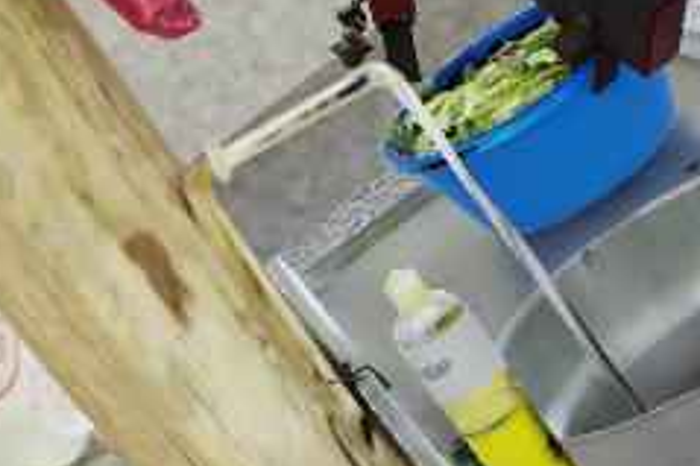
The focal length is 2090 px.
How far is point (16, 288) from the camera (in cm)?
169.9
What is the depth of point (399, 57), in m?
2.043
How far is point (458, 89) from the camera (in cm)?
213.6
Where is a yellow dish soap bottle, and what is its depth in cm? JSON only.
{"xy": [449, 332], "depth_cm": 146.7}
